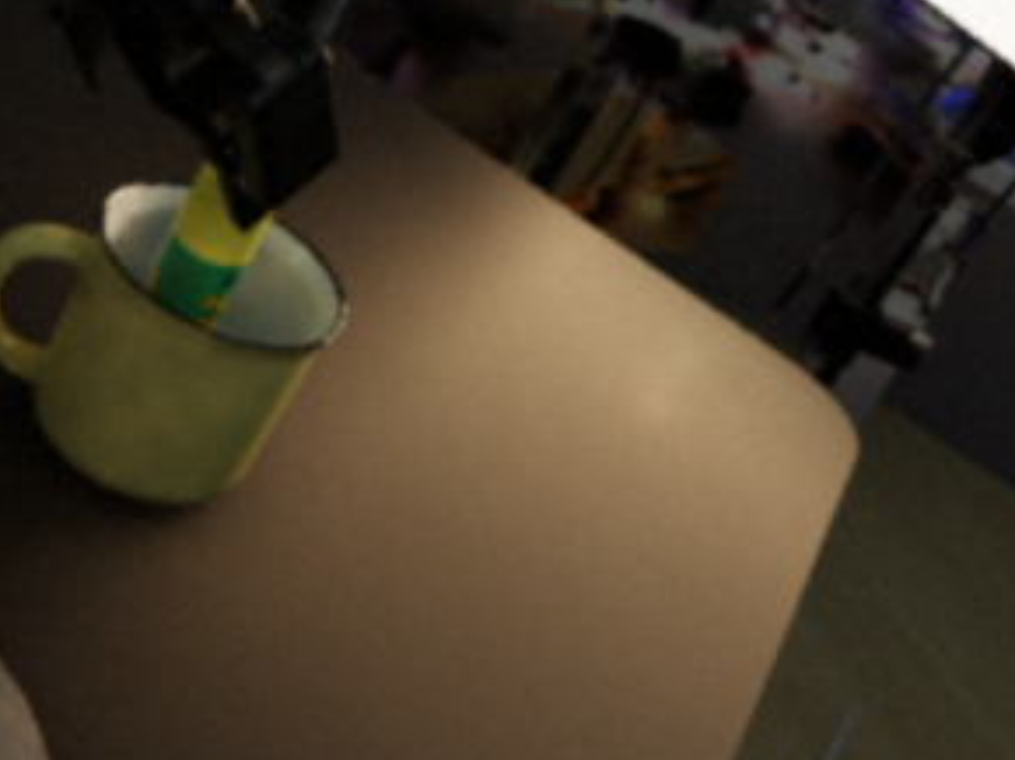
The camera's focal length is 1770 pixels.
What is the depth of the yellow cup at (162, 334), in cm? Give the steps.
Physical size ~ 11.5 cm
Endpoints: (10, 231), (279, 413)
Size in the image = sqrt((279 - 10)**2 + (413 - 231)**2) = 325 px
Distance = focal length * physical size / size in the image = 1770 * 11.5 / 325 = 62.6 cm
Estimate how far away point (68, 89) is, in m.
0.870
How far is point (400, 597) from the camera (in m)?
0.672
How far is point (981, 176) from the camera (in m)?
1.512
